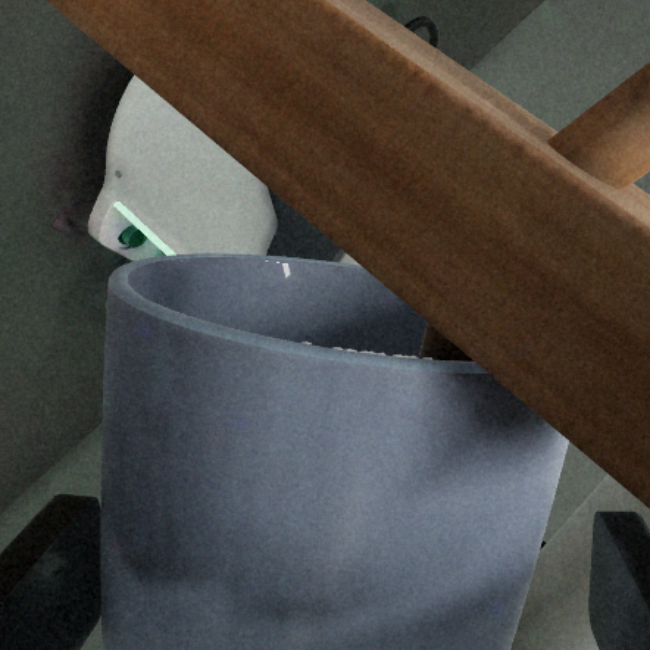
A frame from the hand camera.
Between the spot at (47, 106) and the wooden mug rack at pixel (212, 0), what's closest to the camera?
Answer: The wooden mug rack at pixel (212, 0)
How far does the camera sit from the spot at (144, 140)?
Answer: 43.5 centimetres
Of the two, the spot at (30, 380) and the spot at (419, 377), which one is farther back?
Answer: The spot at (30, 380)
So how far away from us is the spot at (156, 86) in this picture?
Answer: 12.9 centimetres
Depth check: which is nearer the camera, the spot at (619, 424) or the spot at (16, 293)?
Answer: The spot at (619, 424)
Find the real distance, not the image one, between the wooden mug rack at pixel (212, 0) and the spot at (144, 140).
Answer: 32.4 centimetres
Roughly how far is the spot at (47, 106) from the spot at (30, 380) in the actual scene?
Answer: 19.8 centimetres
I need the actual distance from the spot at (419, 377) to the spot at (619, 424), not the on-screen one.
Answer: 2.5 centimetres
